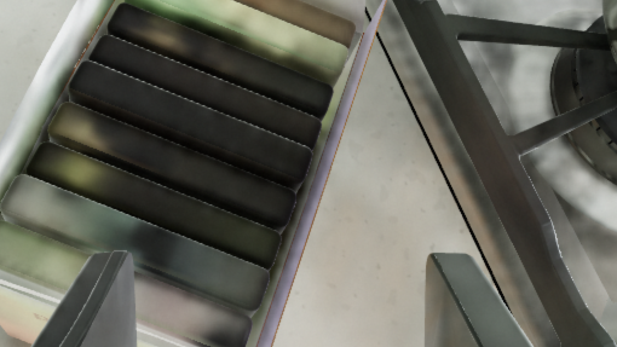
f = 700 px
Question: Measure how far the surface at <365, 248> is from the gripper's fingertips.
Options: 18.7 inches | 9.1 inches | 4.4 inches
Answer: 9.1 inches

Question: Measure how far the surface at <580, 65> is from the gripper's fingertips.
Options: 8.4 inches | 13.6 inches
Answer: 13.6 inches

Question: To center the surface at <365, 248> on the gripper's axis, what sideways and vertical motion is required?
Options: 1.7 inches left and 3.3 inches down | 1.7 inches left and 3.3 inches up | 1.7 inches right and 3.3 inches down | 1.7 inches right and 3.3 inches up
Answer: 1.7 inches right and 3.3 inches down

